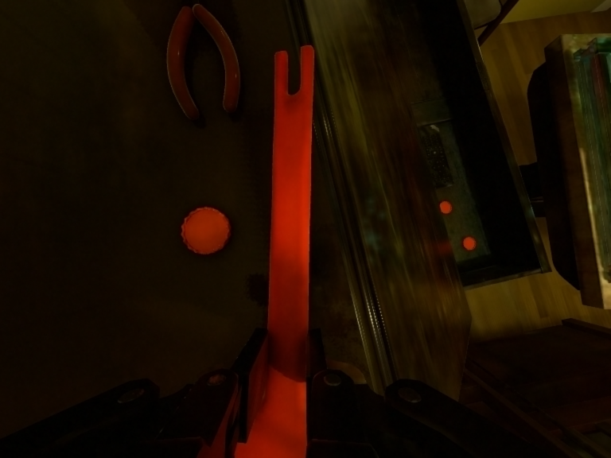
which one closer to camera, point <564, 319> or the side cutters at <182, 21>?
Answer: Point <564, 319> and the side cutters at <182, 21> differ in depth, and the closer of them is the side cutters at <182, 21>.
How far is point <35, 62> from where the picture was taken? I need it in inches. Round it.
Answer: Point <35, 62> is at a depth of 6in.
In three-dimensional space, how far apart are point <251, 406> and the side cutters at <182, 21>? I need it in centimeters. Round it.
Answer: The Euclidean distance from point <251, 406> to the side cutters at <182, 21> measures 23cm.
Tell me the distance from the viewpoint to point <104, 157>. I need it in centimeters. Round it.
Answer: The distance between the lens and point <104, 157> is 15cm.
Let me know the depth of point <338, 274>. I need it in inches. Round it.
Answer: Point <338, 274> has a depth from the camera of 5in.
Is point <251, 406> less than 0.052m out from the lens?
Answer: no
